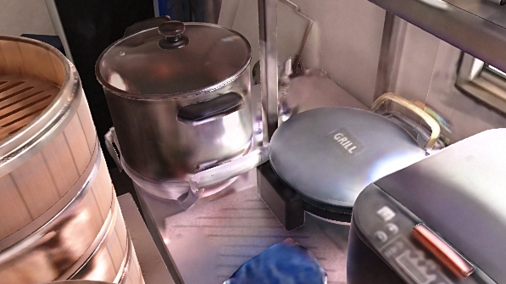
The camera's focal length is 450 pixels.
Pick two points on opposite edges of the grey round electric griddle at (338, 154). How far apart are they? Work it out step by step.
True size: about 34.3 cm
Edge pixels: (271, 210), (406, 99)
Size in pixels = sqrt((406 - 271)^2 + (210 - 99)^2) = 175 px
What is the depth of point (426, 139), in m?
0.890
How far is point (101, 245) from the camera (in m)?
0.378
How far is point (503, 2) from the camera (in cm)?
41.3
